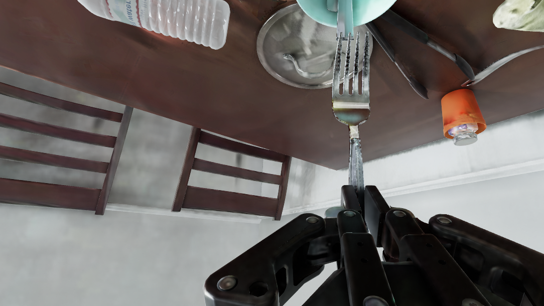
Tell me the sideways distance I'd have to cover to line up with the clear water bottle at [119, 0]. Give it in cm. left 25 centimetres
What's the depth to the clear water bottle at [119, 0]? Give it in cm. around 30 centimetres
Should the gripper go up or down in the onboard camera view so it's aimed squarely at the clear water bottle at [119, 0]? up
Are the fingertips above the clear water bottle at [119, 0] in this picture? no
